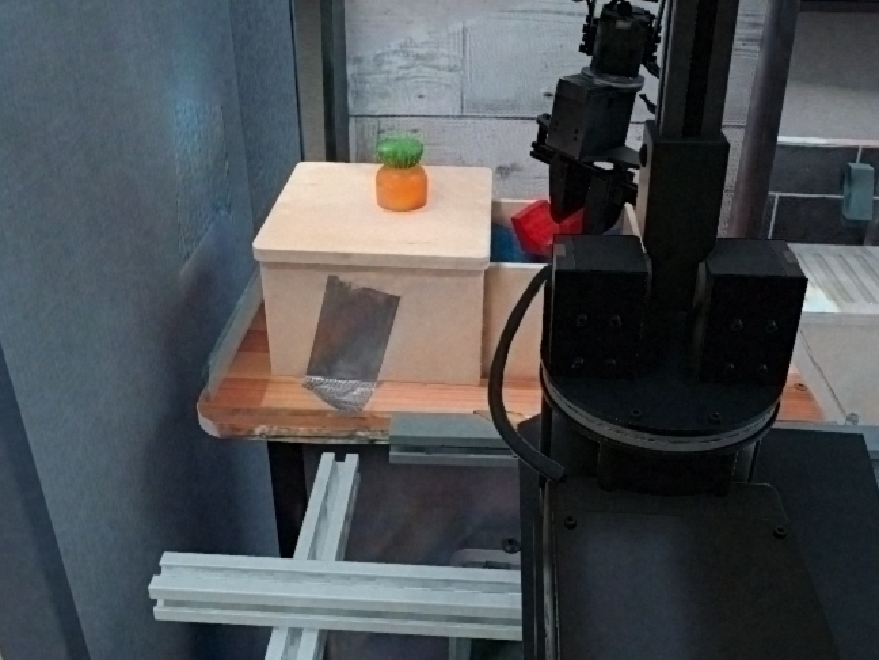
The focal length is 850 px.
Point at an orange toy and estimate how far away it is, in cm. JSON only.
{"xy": [399, 192], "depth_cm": 57.0}
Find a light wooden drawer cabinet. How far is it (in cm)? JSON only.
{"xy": [370, 283], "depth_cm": 54.5}
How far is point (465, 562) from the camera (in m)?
0.595
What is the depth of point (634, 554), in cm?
29.6
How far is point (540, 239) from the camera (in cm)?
60.2
